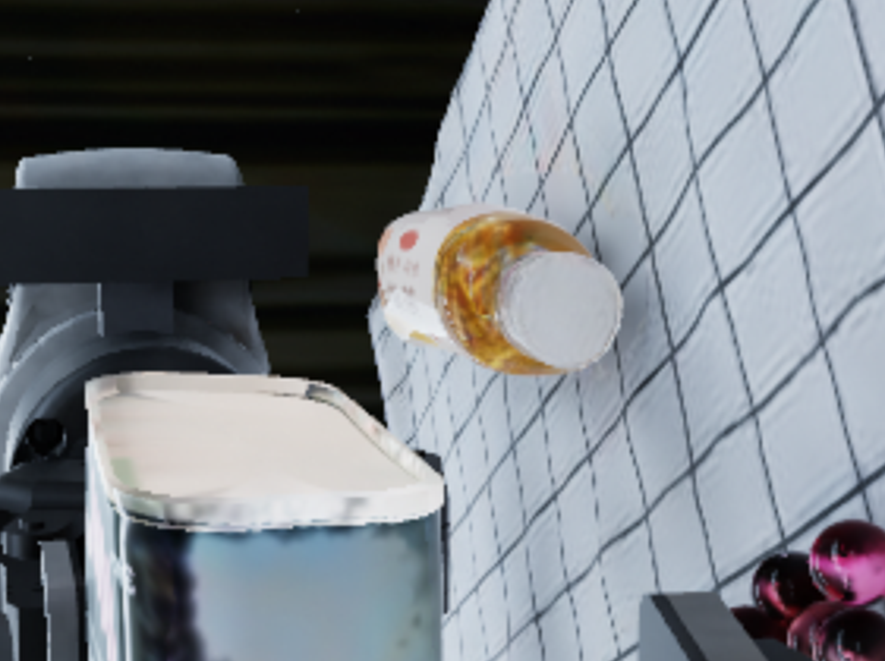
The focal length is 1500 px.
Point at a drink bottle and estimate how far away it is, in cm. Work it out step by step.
Position in the image: (445, 297)
Endpoints: (472, 361), (490, 205)
Span in pixels = sqrt((490 - 472)**2 + (361 - 205)**2) = 157 px
Physical span ~ 5.8 cm
Distance = focal length * physical span / span in pixels = 1500 * 5.8 / 157 = 55.4 cm
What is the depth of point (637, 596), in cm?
51.0
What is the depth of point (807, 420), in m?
0.38
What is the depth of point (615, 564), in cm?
52.7
